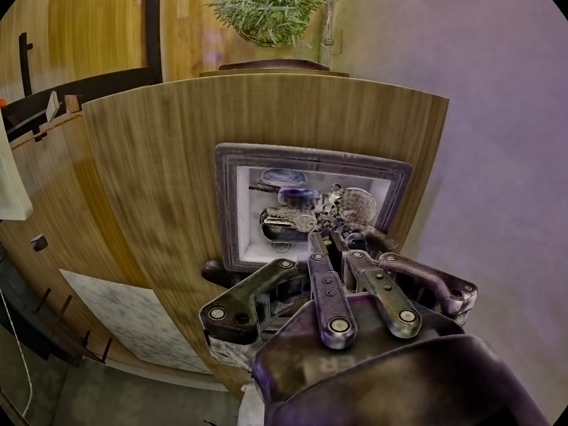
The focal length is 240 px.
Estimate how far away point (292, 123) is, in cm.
18.4
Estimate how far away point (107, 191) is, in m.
0.216
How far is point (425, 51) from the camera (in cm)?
18.3
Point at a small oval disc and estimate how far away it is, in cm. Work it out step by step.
Pixel: (298, 179)
Endpoints: (261, 176), (307, 179)
Apparent size = √((307 - 261)² + (179 - 176)²) = 46 px
Actual size ≈ 3.6 cm
Depth = focal length × actual size / apparent size = 240 × 3.6 / 46 = 18.8 cm
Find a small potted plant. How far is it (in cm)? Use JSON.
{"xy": [275, 30], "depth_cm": 44.5}
